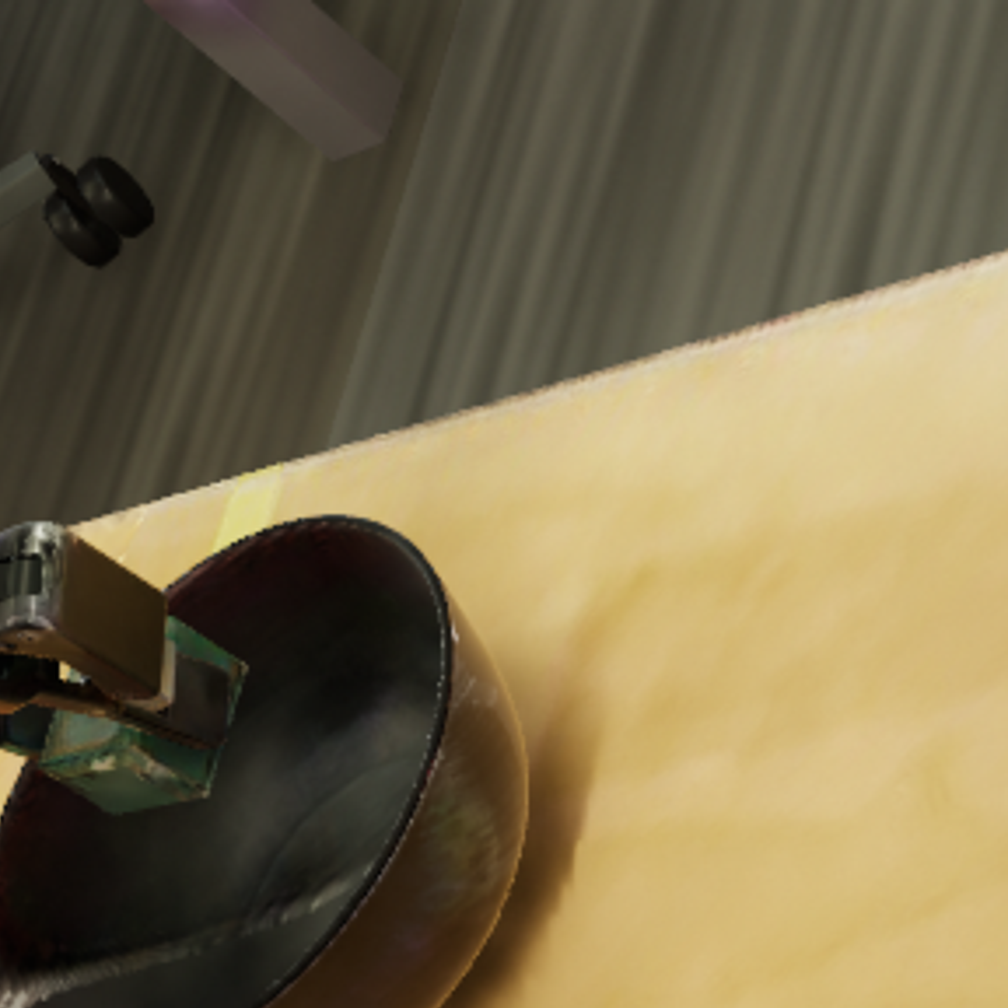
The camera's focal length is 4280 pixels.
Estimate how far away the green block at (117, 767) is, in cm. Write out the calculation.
Actual size ~ 4.7 cm
Edge pixels: (42, 749), (209, 790)
Size in pixels = sqrt((209 - 42)**2 + (790 - 749)**2) = 172 px
Depth = focal length * actual size / size in pixels = 4280 * 4.7 / 172 = 117.0 cm
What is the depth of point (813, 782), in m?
1.052
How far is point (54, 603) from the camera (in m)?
1.008
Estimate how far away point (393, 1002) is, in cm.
107.7
